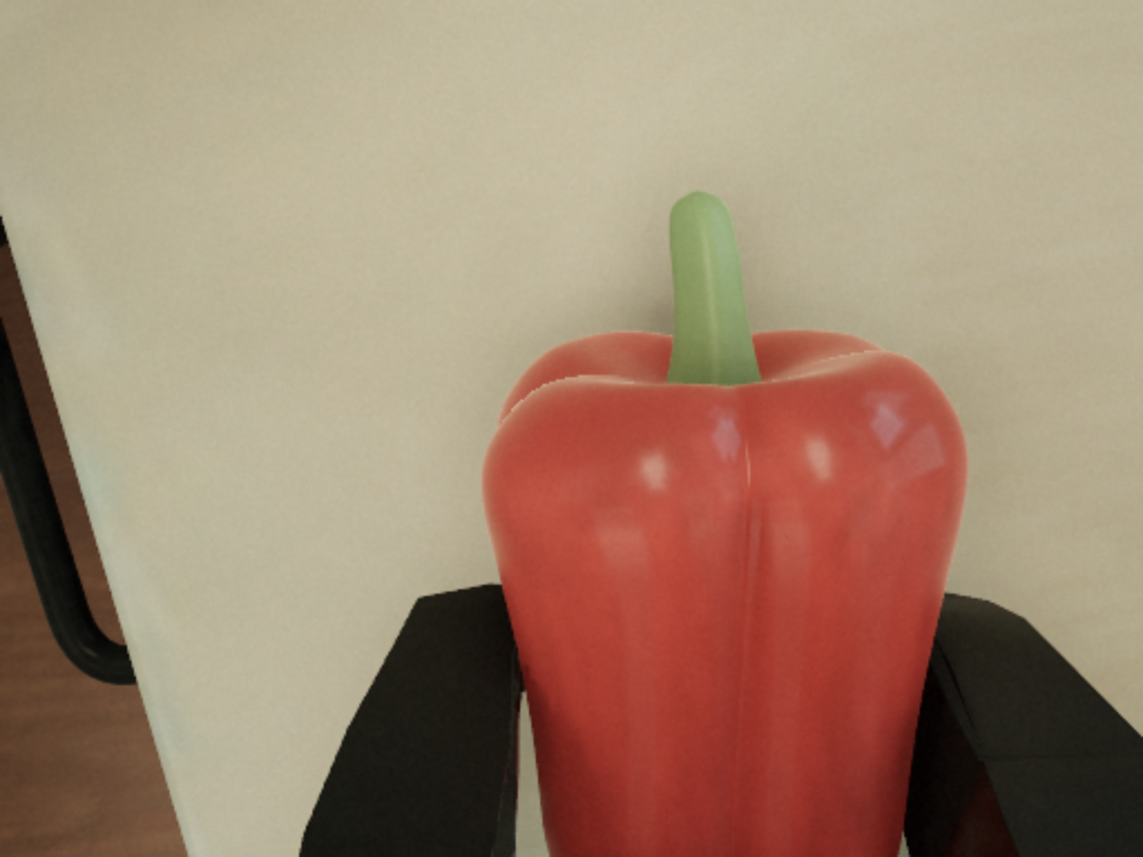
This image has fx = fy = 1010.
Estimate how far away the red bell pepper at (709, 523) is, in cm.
8.7
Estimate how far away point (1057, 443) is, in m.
0.128
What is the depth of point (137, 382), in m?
0.136
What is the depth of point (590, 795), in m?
0.093
